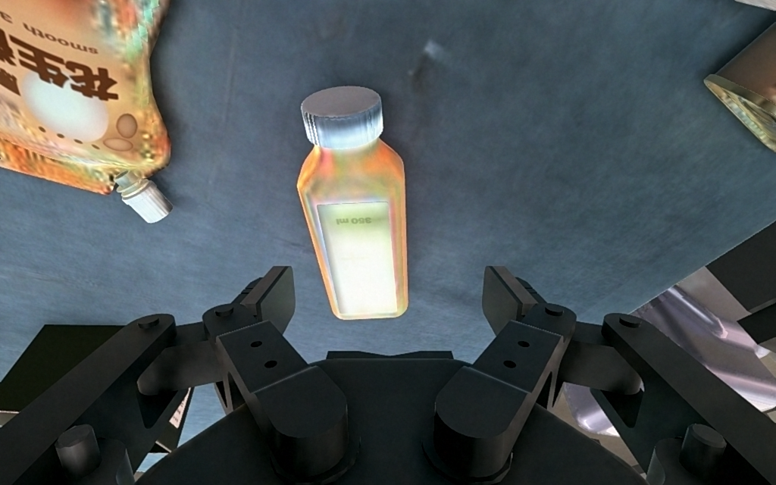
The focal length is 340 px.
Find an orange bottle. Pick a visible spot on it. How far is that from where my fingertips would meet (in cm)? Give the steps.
Where the fingertips would meet: pixel (388, 282), depth ≈ 15.1 cm
Orange bottle: pixel (337, 195), depth ≈ 18.8 cm
Ahead = object depth - fingertip depth = 18.8 - 15.1 = 3.7 cm
Right of the fingertips ≈ -2.8 cm
Down from the fingertips ≈ -4.3 cm
Straight-line distance = √(ahead² + right² + down²) = √(3.7² + (-2.8)² + (-4.3)²) = 6.3 cm
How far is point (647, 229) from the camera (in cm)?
26.8
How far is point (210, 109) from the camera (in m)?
0.194
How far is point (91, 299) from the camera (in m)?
0.308
